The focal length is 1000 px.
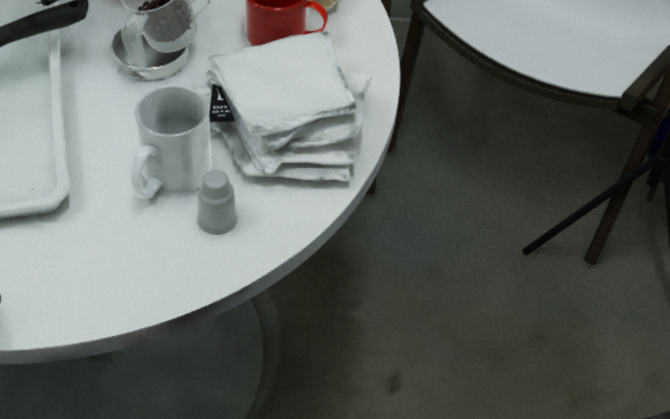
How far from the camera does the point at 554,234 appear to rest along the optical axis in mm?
1976

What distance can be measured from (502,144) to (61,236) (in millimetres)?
1329

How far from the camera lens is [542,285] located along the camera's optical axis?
1.989 m

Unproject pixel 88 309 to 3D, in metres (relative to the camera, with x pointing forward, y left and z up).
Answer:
(1.043, 0.259, -0.105)

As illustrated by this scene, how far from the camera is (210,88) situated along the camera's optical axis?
48.43 inches

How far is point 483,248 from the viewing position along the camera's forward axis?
6.696ft

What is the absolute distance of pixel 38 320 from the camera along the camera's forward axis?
1031 mm

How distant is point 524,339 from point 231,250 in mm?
952

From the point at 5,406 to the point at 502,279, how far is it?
96.6cm

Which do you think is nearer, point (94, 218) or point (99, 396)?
point (94, 218)

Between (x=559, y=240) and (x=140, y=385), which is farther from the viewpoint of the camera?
(x=559, y=240)

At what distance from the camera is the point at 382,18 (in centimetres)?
137.6

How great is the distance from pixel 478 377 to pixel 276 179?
82.5cm

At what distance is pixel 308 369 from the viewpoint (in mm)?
1834

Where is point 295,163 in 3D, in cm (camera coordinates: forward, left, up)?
(116.4, 4.6, 5.4)

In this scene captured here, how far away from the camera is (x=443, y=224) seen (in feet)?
6.807

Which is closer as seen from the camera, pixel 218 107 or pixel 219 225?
pixel 219 225
